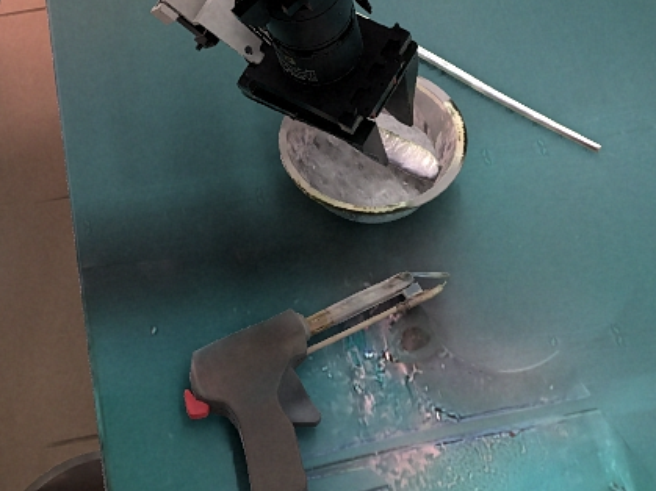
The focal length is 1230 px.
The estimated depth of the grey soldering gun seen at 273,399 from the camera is 0.801 m.
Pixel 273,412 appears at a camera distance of 0.796 m.
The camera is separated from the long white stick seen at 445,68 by 0.985 m.
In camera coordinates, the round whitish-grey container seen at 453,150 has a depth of 0.904 m.
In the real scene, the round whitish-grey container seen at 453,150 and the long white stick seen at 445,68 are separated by 0.108 m, point to point.
